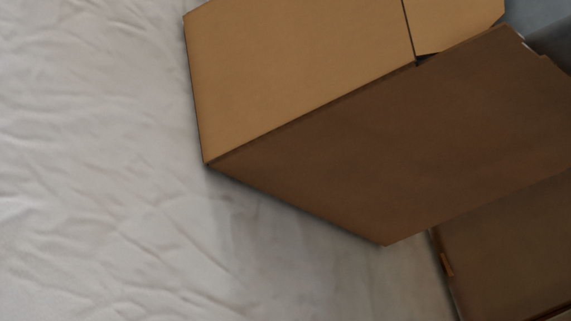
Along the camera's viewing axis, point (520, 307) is 921 mm out.
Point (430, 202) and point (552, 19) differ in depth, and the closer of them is point (552, 19).
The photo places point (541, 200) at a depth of 917 mm.
